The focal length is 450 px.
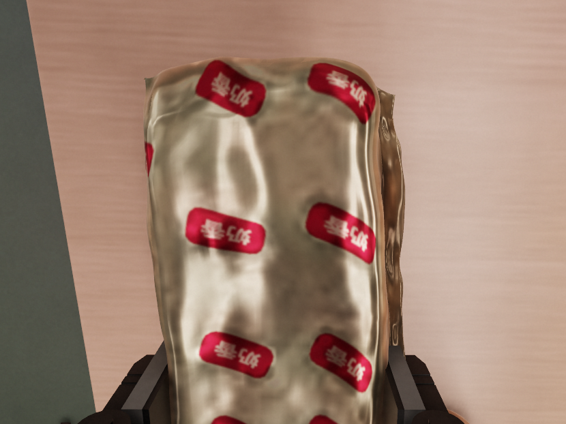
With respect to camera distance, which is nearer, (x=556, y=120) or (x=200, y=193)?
(x=200, y=193)

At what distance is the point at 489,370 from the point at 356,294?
0.17m

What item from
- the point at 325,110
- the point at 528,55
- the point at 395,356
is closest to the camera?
the point at 325,110

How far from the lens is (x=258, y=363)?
12.0 cm

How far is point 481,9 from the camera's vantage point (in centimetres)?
20.1

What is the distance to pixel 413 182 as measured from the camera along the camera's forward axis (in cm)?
21.9

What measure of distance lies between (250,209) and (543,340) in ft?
0.67

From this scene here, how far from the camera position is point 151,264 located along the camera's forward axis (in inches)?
9.22

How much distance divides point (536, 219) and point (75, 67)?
23.1 cm

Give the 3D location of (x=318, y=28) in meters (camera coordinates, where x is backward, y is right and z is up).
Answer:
(-0.206, 0.016, 0.082)

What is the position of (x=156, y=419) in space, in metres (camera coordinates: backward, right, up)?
(-0.113, -0.031, -0.052)

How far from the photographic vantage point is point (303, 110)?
0.346 ft

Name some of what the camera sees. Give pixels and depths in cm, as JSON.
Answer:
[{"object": "gold snack bar", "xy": [299, 393], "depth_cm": 12.2}]

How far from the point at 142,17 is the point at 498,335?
0.23 m

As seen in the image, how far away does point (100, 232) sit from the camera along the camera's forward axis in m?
0.23

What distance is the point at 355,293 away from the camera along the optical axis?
114 mm

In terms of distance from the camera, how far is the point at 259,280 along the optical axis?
0.12m

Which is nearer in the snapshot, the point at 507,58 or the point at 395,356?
the point at 395,356
